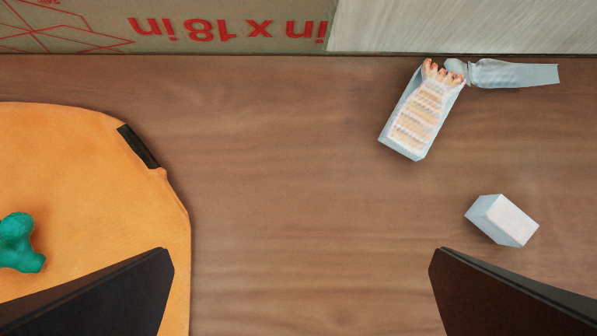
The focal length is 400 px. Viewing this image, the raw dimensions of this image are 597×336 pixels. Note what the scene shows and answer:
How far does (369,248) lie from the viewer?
320 mm

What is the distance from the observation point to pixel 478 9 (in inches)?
10.97

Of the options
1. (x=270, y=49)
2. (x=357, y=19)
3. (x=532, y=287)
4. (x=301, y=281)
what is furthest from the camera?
(x=270, y=49)

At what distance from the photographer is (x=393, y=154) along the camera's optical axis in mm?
328

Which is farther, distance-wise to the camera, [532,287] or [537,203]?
[537,203]

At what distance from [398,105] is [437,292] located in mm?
226

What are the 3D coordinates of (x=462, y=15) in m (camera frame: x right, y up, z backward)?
(0.118, 0.110, -0.286)

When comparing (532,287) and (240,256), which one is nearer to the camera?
(532,287)

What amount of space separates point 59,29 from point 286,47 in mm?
178

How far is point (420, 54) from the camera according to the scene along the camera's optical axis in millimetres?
344

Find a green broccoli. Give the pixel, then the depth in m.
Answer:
(19,253), 0.295 m

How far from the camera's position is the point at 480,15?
0.938ft

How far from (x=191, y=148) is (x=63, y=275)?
0.465 ft

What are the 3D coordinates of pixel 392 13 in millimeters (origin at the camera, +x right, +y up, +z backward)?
(68, 110, -284)

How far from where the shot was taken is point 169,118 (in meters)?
0.331

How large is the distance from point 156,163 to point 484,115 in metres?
0.273

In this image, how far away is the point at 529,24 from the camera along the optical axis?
29.6cm

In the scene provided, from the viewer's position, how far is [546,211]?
323mm
